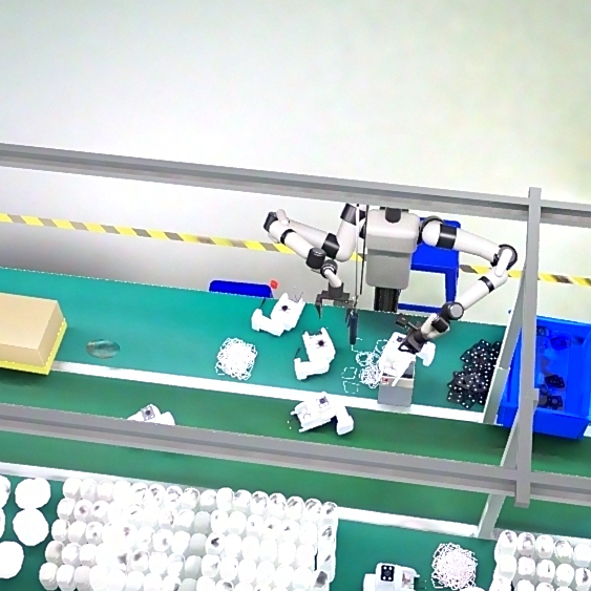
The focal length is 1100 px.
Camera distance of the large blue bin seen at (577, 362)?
13.9 ft
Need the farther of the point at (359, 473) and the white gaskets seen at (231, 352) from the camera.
the white gaskets seen at (231, 352)
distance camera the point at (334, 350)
14.1 ft
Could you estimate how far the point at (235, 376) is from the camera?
13.9 ft
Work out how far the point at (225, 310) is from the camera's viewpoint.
14.5 ft
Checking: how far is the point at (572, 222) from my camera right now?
11.1 ft
